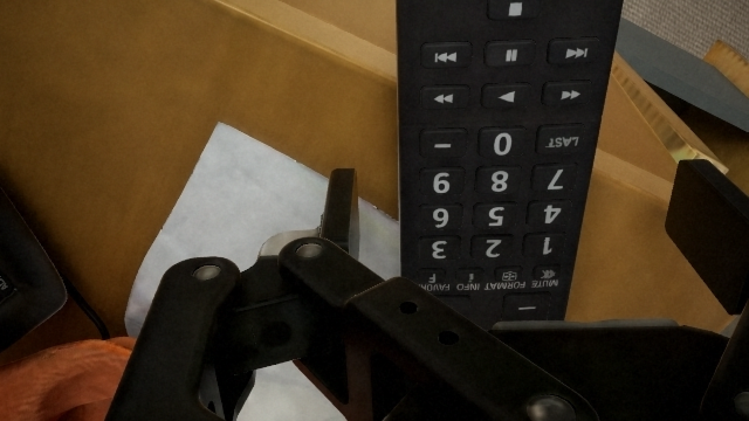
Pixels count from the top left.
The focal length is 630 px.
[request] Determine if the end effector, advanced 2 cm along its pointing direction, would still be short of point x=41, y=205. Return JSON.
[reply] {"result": false}
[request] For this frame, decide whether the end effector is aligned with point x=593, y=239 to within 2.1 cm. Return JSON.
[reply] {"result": false}
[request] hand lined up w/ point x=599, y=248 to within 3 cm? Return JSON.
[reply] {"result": false}
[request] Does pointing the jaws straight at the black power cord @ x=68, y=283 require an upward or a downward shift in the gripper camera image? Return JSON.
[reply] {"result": "down"}
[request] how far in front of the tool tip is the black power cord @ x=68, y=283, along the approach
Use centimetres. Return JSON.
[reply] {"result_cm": 0.7}
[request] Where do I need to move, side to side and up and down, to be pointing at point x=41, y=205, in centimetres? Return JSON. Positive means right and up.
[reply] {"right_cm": -13.7, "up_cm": -1.4}
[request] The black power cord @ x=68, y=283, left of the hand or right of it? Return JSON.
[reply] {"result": "left"}
